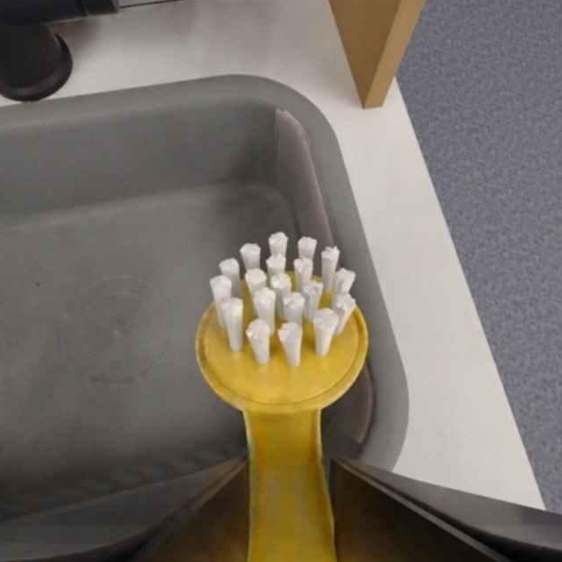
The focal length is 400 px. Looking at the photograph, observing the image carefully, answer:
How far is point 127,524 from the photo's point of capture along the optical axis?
3.0cm

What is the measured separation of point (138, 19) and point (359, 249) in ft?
0.49

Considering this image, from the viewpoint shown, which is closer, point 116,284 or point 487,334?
point 116,284

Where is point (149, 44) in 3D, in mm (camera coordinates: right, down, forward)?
(-60, -108, 182)

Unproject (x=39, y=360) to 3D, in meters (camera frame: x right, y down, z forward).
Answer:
(-0.125, 0.041, 0.206)

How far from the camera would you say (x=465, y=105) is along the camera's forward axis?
3.113 feet

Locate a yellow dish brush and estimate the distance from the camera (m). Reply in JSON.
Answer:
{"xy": [310, 348], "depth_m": 0.092}

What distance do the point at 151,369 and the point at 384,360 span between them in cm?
12.4

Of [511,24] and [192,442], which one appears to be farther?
[511,24]

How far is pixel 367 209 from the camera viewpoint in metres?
0.16

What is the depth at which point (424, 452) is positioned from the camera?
0.14 metres

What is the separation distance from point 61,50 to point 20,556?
0.21 metres

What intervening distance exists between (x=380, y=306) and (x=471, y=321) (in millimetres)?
37

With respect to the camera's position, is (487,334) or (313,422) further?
(487,334)

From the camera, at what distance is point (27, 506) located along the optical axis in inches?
7.37

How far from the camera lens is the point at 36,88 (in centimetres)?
16.8

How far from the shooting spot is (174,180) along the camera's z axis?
0.22 meters

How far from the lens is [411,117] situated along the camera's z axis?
0.93 meters
